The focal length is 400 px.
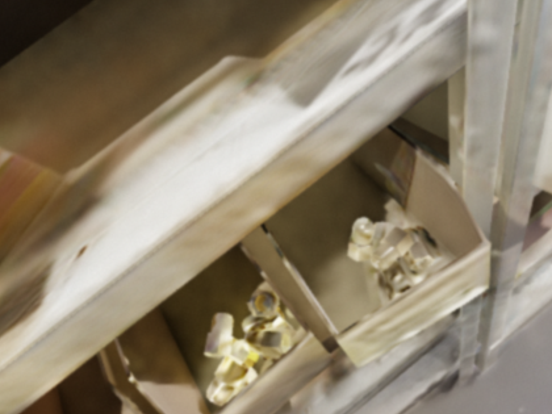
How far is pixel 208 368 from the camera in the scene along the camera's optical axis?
36.7cm

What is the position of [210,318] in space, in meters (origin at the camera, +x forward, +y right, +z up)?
(0.400, -0.064, -0.114)

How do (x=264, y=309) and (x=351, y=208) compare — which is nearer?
(x=264, y=309)

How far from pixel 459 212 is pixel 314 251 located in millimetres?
153

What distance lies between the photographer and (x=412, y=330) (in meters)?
0.314

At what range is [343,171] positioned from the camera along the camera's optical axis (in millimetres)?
452

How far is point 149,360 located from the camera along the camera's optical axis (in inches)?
12.35

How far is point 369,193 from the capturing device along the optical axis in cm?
42.0

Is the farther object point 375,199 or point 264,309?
point 375,199

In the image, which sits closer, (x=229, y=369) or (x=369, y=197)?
(x=229, y=369)

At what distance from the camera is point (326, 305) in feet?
1.189

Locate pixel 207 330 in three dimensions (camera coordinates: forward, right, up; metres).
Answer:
(0.393, -0.067, -0.124)

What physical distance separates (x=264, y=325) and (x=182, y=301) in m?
0.115

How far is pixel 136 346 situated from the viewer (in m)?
0.312

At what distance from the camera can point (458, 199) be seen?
27.8 centimetres

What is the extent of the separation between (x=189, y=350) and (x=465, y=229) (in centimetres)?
27.2

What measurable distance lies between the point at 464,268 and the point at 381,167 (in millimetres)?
133

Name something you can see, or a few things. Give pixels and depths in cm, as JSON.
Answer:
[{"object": "gold fittings", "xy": [272, 325], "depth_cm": 34.6}]
